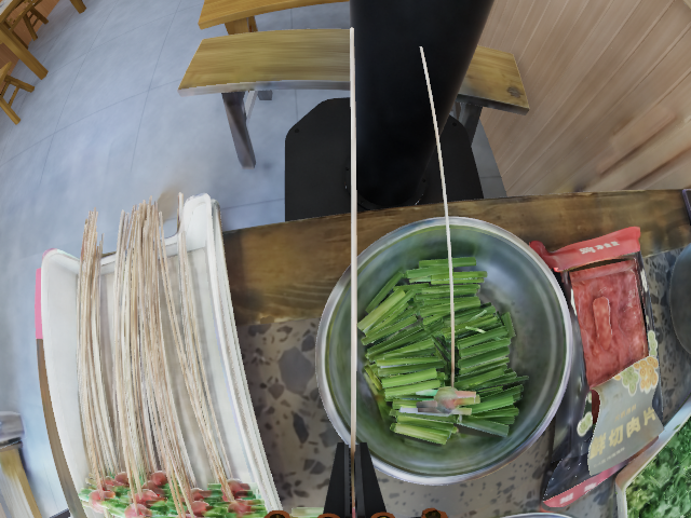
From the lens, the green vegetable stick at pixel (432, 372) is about twenty-five centimetres away.
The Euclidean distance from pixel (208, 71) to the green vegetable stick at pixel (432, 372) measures ninety-nine centimetres.
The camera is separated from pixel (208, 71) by seventy-nine centimetres.
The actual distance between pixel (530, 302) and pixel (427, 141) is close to twenty-nine centimetres.
